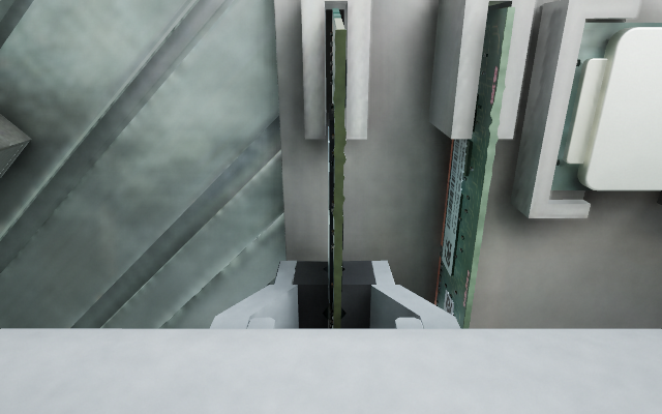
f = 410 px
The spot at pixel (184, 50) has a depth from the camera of 5 inches.
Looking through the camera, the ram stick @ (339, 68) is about 3 inches away.
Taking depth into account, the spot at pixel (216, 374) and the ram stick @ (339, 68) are 2 inches apart.
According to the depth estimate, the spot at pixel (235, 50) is 5 inches from the camera.
